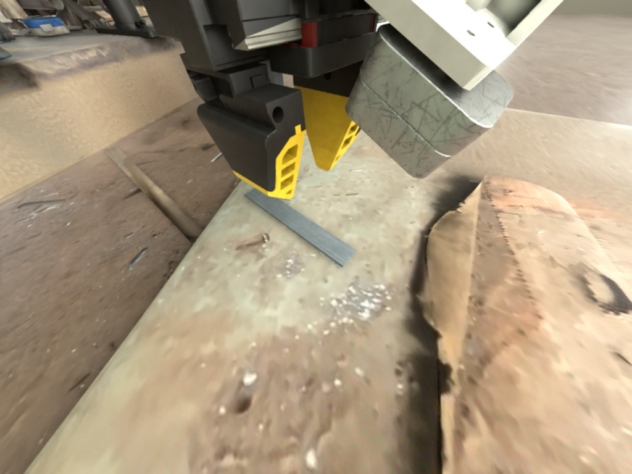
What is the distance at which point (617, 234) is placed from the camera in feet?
0.745

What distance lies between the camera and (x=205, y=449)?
11.3cm

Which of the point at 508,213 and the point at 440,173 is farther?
the point at 440,173

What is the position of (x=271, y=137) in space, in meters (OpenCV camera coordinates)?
(-0.019, -0.042, 0.081)

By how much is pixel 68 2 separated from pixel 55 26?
0.146 m

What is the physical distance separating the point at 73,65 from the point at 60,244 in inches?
15.19

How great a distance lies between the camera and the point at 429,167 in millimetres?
64

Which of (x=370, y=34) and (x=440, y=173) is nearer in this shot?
(x=370, y=34)

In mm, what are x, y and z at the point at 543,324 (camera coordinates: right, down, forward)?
(188, 73, 157)

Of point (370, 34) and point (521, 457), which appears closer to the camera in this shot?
point (370, 34)

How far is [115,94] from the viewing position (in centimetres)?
43.6

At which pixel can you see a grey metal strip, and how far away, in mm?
(317, 240), 198 mm

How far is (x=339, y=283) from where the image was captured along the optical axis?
0.175m

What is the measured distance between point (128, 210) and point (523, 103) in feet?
3.446

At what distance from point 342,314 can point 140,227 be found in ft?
1.069

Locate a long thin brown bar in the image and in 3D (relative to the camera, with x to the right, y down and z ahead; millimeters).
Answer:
(170, 205), at (-240, -51, 313)

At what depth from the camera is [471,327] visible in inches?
6.13

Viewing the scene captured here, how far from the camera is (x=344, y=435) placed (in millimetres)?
118

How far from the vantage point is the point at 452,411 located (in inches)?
4.93
